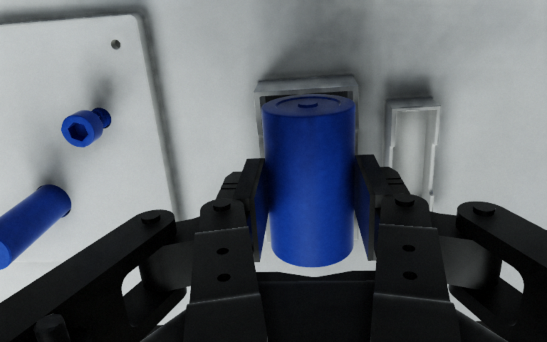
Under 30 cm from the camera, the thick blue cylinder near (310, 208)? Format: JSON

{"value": true}

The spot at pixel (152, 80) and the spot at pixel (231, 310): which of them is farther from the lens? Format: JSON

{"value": "spot at pixel (152, 80)"}

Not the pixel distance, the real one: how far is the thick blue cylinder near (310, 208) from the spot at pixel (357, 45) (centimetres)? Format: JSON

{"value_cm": 6.9}

